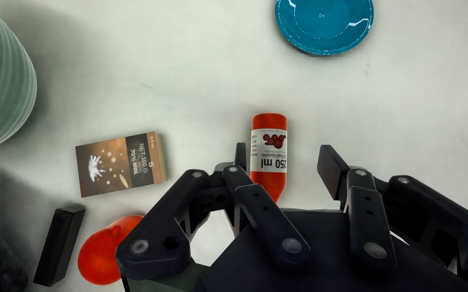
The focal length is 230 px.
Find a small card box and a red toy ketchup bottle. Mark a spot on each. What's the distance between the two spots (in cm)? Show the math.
Small card box: pixel (118, 163), depth ≈ 21.1 cm
Red toy ketchup bottle: pixel (274, 179), depth ≈ 19.7 cm
Gap across the image ≈ 14.2 cm
Depth gap = 21.1 − 19.7 = 1.4 cm
Straight-line distance = √(gap across the image² + depth gap²) = √(14.2² + 1.4²) = 14.3 cm
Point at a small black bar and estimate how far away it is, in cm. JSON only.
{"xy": [56, 265], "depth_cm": 20.3}
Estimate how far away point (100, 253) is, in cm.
16.4
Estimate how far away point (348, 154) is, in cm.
23.2
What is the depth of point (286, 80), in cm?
24.0
